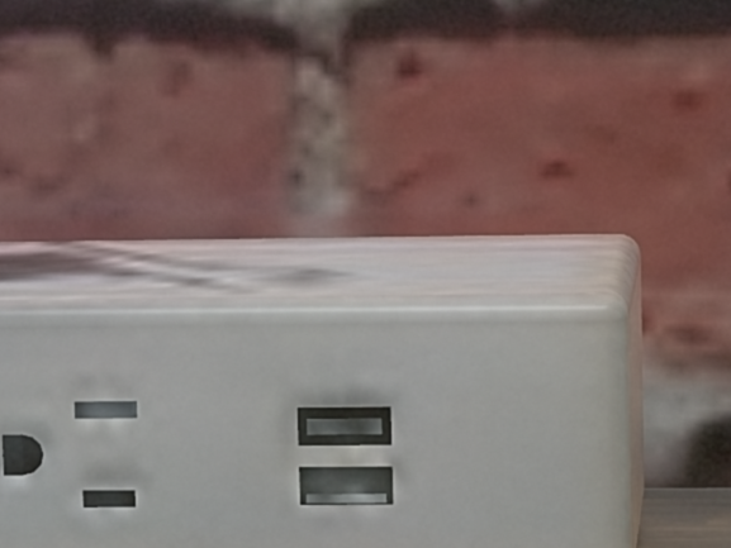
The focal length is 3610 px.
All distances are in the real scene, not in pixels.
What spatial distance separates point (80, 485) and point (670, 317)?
4.97 inches

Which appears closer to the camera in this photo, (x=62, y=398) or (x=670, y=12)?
(x=62, y=398)

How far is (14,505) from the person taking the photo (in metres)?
0.510

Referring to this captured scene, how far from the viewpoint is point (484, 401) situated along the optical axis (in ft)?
1.645

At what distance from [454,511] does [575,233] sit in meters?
0.101

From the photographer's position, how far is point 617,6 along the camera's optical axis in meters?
0.584

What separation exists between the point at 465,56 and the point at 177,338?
0.104m

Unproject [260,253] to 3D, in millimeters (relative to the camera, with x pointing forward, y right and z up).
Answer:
(553, -16, 3)

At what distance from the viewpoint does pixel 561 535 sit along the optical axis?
0.503 m

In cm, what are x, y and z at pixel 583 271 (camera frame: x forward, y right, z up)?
(52.4, 3.2, 0.0)

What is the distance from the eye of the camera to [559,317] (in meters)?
0.499

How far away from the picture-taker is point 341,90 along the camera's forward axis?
0.593 meters

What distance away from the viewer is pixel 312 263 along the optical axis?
1.770 ft

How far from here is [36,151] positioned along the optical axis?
23.65 inches

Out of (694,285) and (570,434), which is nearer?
(570,434)

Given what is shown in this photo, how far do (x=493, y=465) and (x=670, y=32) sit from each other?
11.0cm
